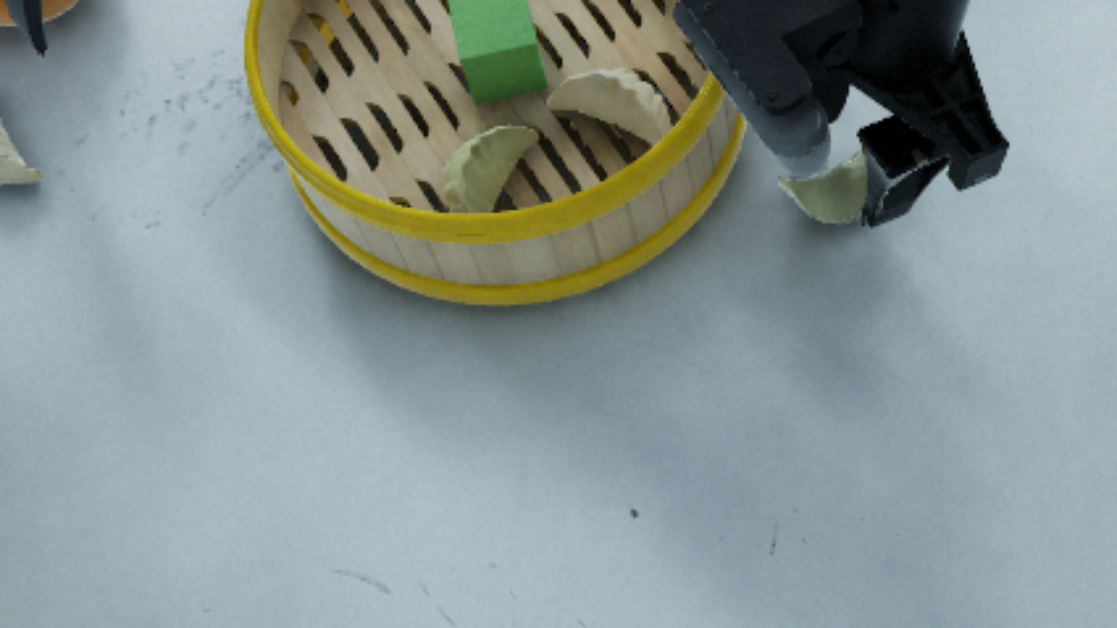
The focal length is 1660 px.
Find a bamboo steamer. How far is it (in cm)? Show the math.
Pixel: (498, 250)
Edge pixels: (278, 152), (738, 152)
Apparent span = 738 - 278 = 460 px
Real span: about 19.9 cm
Distance from the camera = focal length * real span / apparent span = 1660 * 19.9 / 460 = 71.8 cm
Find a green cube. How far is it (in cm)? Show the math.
Pixel: (487, 32)
Edge pixels: (457, 53), (535, 36)
Apparent span = sqrt((535 - 457)^2 + (53 - 36)^2) = 80 px
Real span: about 3.4 cm
Distance from the camera = focal length * real span / apparent span = 1660 * 3.4 / 80 = 70.5 cm
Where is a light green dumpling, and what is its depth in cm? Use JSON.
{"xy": [492, 158], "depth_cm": 71.9}
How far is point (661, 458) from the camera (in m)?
0.71
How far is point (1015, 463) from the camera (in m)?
0.70
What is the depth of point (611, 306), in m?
0.74
